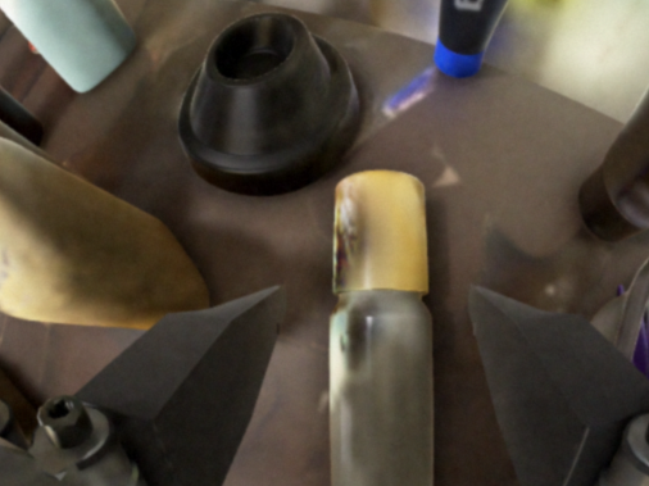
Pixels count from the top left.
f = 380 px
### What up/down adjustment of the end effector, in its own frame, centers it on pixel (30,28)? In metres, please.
0.101 up

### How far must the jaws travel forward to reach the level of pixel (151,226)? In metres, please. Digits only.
0.033

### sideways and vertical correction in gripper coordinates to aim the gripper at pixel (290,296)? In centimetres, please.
3.2 left, 2.0 down

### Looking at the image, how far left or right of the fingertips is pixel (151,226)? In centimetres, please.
8.2 left

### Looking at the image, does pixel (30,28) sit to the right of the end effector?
No.

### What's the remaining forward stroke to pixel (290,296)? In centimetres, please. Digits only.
4.2

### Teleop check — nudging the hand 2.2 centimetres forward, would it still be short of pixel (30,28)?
Yes.

